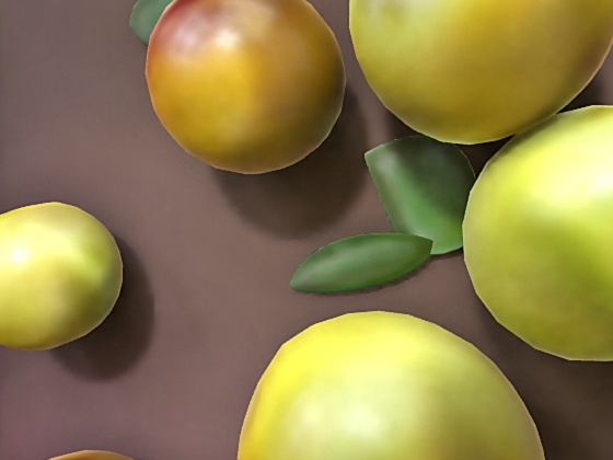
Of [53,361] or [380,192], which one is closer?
[380,192]

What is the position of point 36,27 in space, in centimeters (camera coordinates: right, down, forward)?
(-5.8, -4.5, 12.8)

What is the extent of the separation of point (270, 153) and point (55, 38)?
0.066 meters

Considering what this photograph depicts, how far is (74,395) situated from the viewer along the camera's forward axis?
0.434 ft

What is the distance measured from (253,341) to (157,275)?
2.5 cm

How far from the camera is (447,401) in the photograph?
0.077 meters

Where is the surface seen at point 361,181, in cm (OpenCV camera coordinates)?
(1.2, -1.0, 11.4)

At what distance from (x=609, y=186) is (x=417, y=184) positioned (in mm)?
45

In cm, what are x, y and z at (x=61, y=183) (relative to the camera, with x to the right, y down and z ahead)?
(-5.3, -1.1, 12.9)

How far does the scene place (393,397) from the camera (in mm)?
77

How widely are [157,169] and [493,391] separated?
0.273ft

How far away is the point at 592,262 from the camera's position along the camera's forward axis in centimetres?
6.9

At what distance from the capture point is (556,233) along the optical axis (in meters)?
0.071

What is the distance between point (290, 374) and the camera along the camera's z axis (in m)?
0.085

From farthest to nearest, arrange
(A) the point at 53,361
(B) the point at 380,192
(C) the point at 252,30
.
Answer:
(A) the point at 53,361 > (B) the point at 380,192 > (C) the point at 252,30

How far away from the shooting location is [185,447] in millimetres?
127

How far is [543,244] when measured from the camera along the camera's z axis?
73 mm

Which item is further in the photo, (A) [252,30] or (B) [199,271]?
(B) [199,271]

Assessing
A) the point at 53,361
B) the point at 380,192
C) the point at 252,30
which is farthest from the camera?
the point at 53,361

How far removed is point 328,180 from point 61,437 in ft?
0.270

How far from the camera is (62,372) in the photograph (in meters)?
0.133

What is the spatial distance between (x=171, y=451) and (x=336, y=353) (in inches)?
2.45

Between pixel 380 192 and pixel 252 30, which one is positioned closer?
pixel 252 30
